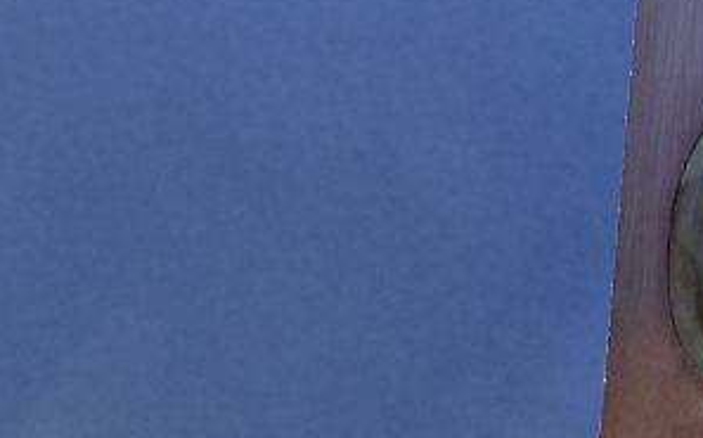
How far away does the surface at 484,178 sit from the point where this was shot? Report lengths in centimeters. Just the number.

25.8

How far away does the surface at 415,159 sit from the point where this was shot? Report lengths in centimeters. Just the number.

24.7

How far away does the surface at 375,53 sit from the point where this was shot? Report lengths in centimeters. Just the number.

23.5

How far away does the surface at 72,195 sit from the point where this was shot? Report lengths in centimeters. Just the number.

21.0

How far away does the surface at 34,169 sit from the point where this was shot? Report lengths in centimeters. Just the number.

20.6

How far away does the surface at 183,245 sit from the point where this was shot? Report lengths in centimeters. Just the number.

22.4

